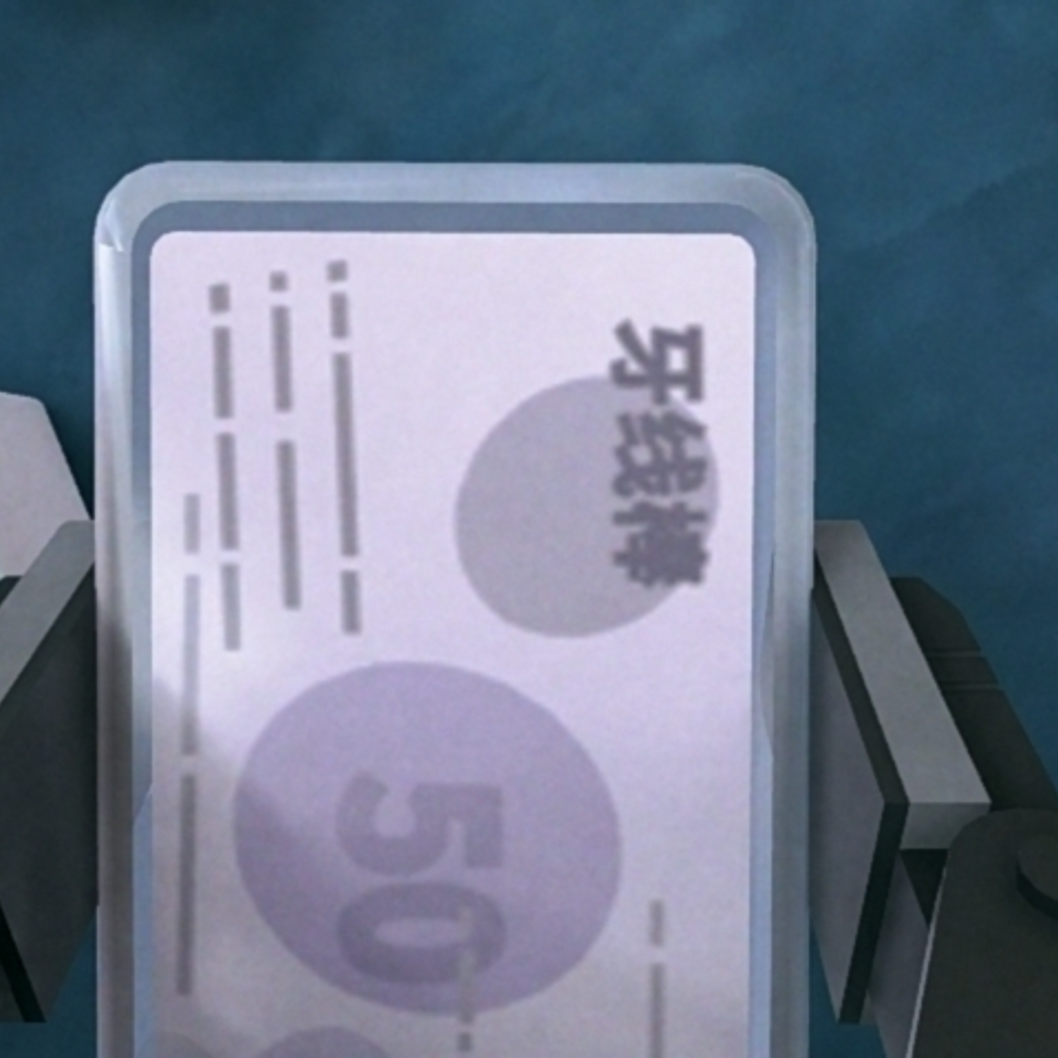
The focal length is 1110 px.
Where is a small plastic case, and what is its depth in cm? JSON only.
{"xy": [583, 596], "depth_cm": 8.7}
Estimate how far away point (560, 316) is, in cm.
8.7
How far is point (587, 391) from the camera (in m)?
0.087
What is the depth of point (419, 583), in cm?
8.7
